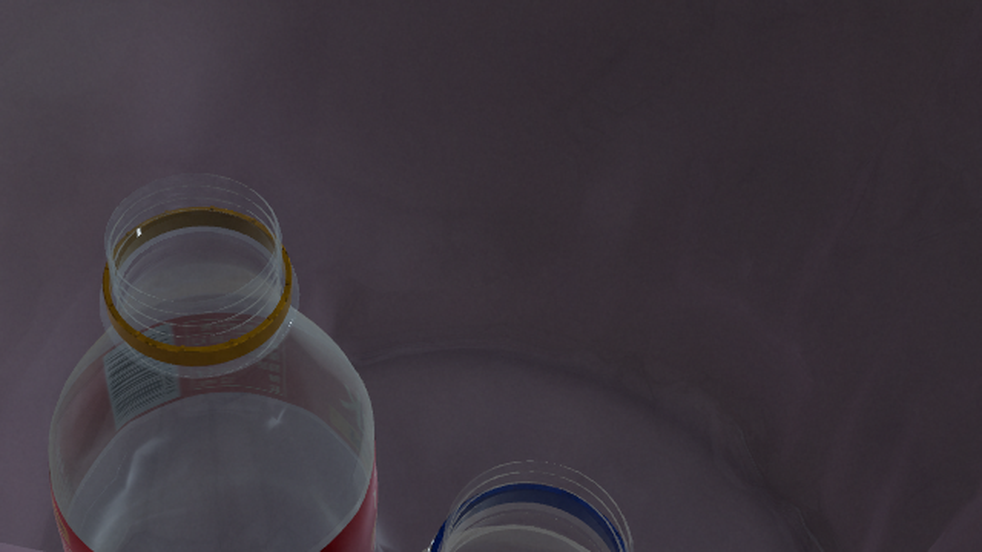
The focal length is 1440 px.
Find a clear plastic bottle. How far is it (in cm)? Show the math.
Position in the image: (178, 445)
Edges: (78, 362), (349, 362)
Apparent size = 349 − 78 = 271 px
Real size ≈ 4.8 cm
Distance from the camera = focal length × real size / apparent size = 1440 × 4.8 / 271 = 25.5 cm
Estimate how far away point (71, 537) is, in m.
0.259
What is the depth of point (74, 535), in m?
0.257
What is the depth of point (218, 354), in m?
0.224
